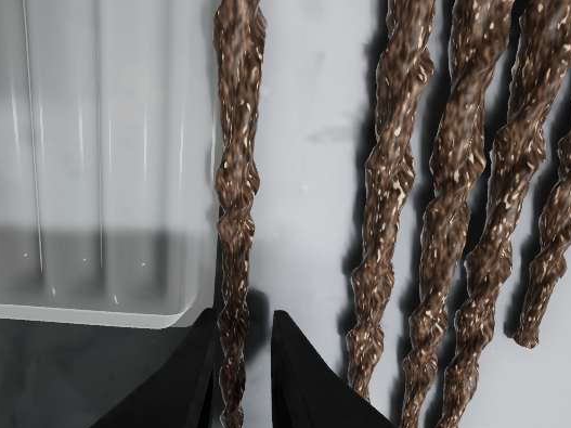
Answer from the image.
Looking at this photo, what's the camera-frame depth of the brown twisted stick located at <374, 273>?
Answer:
11.2 cm
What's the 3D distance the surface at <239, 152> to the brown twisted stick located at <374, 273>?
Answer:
4.4 cm
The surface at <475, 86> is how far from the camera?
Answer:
10.2 cm
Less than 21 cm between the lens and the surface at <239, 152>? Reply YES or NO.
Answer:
YES
